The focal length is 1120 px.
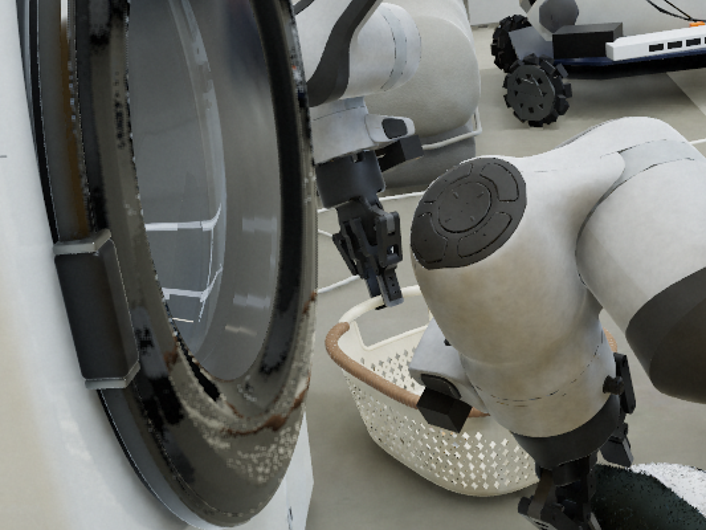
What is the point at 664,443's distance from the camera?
1144 mm

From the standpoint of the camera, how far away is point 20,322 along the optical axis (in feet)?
1.46

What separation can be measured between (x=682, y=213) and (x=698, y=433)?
62.9cm

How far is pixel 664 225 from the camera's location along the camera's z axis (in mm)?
583

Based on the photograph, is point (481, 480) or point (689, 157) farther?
point (481, 480)

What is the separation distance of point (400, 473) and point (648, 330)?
61.3cm

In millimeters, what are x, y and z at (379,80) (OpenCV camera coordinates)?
(27, -192, 1173)

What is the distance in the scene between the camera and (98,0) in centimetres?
50.4

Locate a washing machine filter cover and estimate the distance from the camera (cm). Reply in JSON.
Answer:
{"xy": [294, 486], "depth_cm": 99.2}

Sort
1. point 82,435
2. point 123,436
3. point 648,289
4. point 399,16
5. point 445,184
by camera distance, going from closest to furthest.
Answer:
point 82,435
point 123,436
point 648,289
point 445,184
point 399,16

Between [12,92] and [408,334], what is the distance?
0.86 m

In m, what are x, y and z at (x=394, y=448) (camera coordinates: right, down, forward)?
(0.042, 0.188, 1.152)

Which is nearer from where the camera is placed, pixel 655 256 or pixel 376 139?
pixel 655 256

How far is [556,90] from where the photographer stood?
7.618 ft

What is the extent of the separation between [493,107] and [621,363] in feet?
6.16

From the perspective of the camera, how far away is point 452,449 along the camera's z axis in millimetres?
1054

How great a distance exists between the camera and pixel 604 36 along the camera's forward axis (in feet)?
7.70

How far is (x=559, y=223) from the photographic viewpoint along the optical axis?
0.61 m
